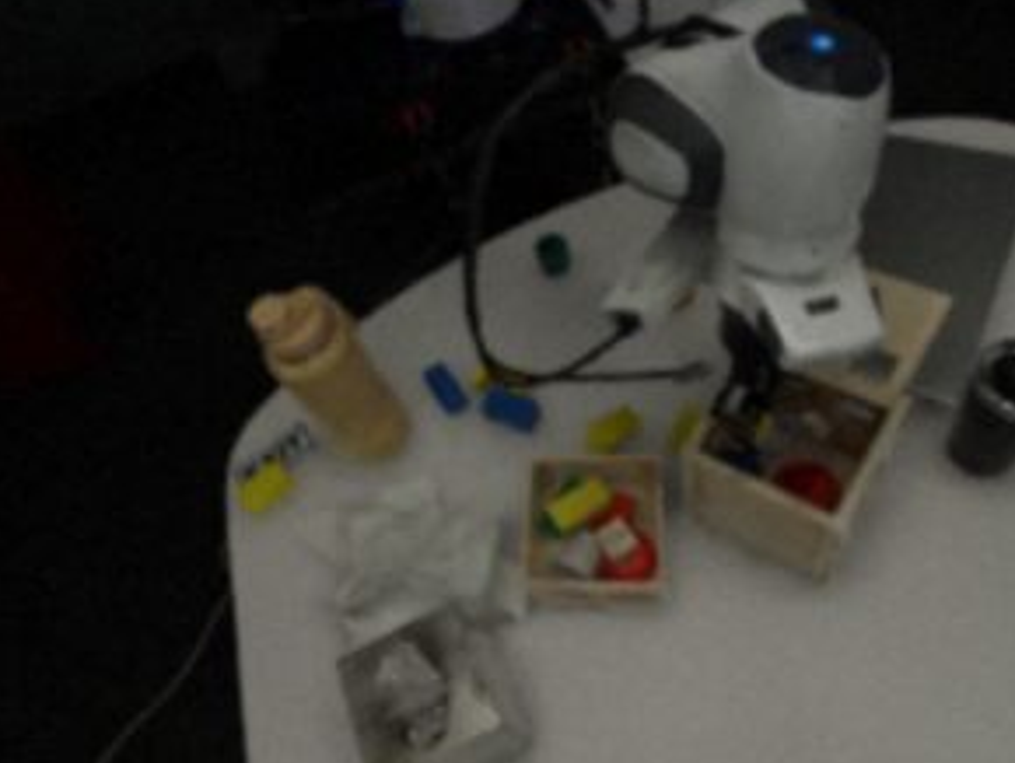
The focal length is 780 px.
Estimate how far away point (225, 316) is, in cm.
209.2
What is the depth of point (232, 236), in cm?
225.6
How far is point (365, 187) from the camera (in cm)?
97.6
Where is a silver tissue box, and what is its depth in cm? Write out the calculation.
Pixel: (397, 694)
Edge pixels: (357, 739), (499, 667)
Size in pixels = sqrt((499 - 357)^2 + (739 - 667)^2) = 159 px
True size ≈ 14.2 cm
Depth = focal length * true size / size in pixels = 780 * 14.2 / 159 = 69.7 cm
